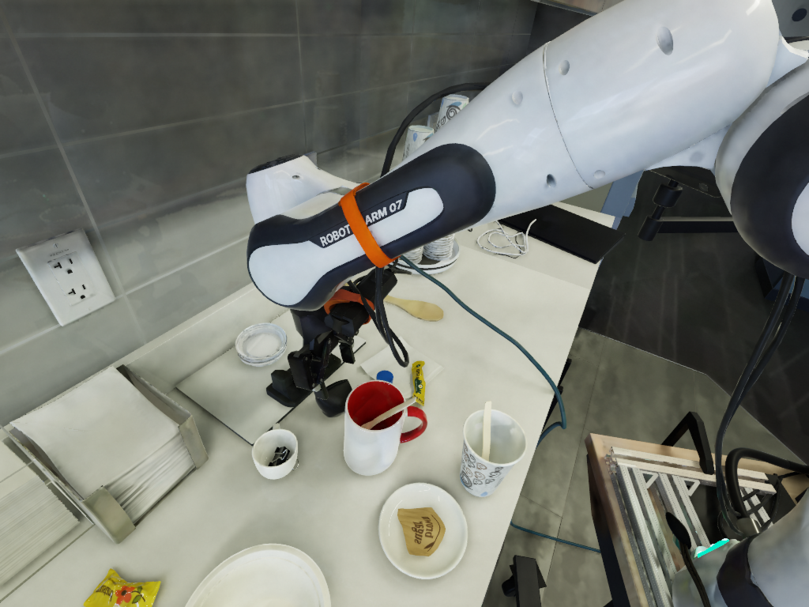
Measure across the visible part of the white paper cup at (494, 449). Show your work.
Real size: about 12.6 cm
Edge pixels: (491, 494), (497, 410)
Size in the image = sqrt((497 - 491)^2 + (494 - 410)^2) = 84 px
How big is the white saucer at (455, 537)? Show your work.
Real size: about 12.0 cm
Edge pixels: (378, 531), (467, 531)
Size in the image = 467 - 378 = 89 px
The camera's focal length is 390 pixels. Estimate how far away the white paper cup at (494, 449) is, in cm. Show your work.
Distance from the camera = focal length * real size / size in the image = 390 * 12.6 / 84 = 58.5 cm
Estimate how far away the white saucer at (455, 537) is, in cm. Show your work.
Distance from the camera = focal length * real size / size in the image = 390 * 12.0 / 89 = 52.6 cm
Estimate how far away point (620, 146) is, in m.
0.244
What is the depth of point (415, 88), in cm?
104.6
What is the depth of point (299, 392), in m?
0.681
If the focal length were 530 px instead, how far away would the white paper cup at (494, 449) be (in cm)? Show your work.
Distance from the camera = focal length * real size / size in the image = 530 * 12.6 / 84 = 79.5 cm
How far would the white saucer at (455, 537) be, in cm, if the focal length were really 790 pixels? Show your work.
Distance from the camera = focal length * real size / size in the image = 790 * 12.0 / 89 = 106.5 cm
